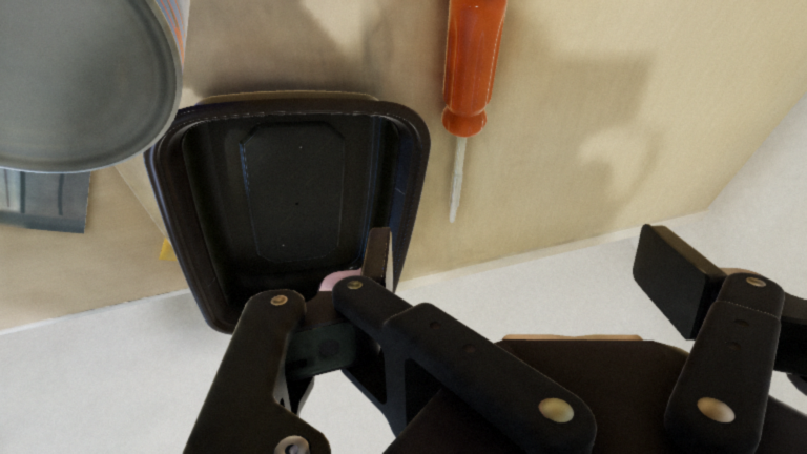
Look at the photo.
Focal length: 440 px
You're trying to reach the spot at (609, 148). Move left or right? I'm going with right.
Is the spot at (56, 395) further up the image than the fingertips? No.
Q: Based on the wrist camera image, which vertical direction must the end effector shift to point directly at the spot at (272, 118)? Move the hand up.
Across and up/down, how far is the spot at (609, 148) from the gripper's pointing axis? It's 127 mm to the right and 20 mm down in the gripper's frame.
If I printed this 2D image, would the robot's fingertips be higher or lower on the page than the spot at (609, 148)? In the 2D image, the robot's fingertips appear lower than the spot at (609, 148).
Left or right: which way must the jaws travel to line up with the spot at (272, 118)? Left, judging by the image.
